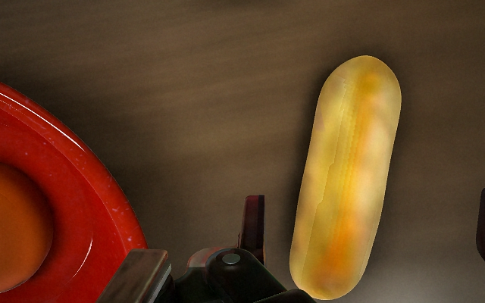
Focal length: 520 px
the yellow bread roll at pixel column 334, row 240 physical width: 31 mm
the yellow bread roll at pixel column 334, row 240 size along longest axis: 97 mm
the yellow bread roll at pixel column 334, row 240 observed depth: 195 mm
